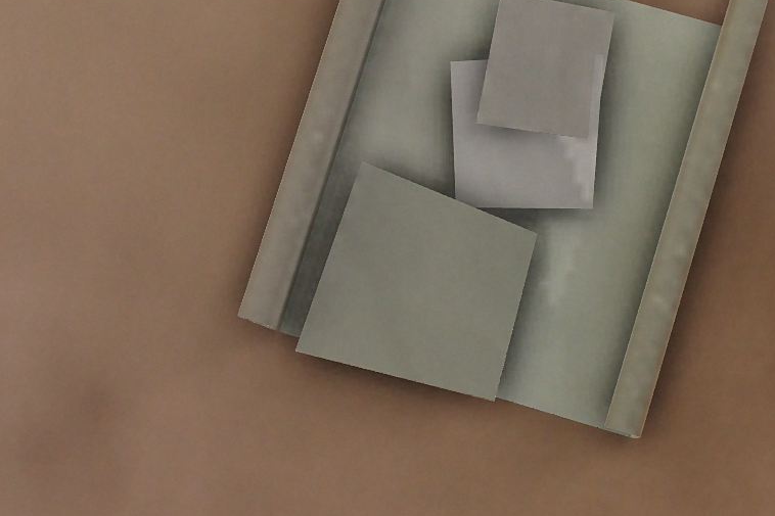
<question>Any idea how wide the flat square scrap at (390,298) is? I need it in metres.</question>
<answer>About 0.025 m across.</answer>
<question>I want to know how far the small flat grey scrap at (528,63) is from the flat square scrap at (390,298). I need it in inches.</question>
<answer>I get 1.4 in.</answer>
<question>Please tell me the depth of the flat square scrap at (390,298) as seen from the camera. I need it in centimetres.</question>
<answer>That's 15.7 cm.</answer>
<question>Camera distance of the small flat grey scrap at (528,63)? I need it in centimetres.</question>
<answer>Roughly 16.2 cm from the viewpoint.</answer>
